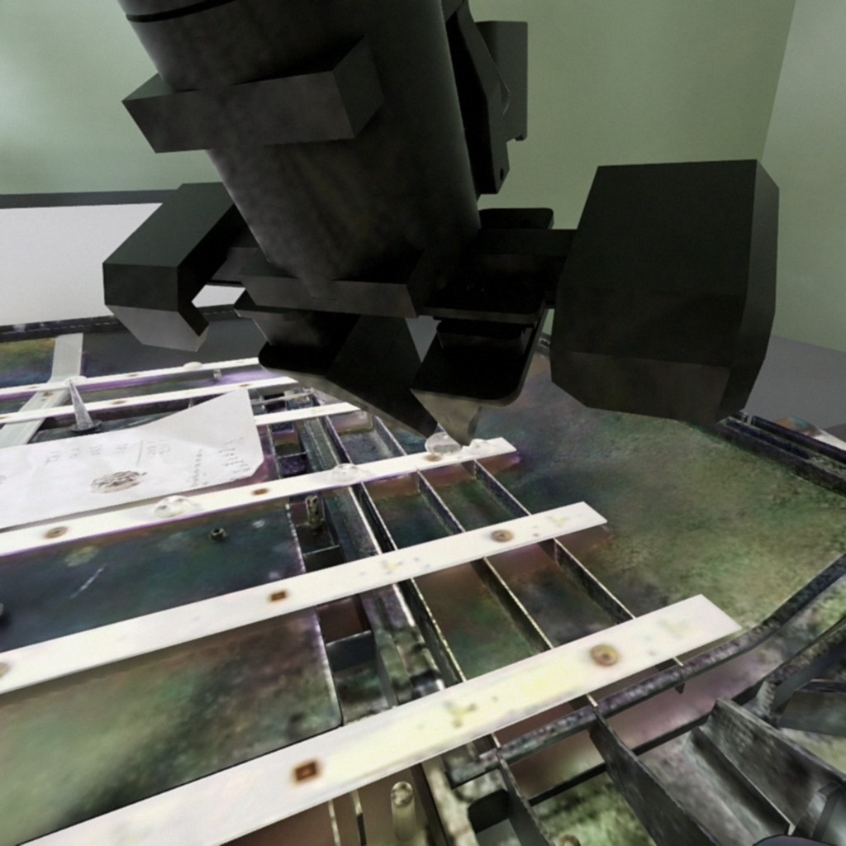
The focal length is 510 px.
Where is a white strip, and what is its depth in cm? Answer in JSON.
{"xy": [227, 818], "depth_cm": 11.8}
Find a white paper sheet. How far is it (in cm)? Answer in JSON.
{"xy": [126, 474], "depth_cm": 25.4}
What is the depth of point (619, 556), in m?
0.210
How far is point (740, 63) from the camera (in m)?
0.975
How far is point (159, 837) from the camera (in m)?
0.115
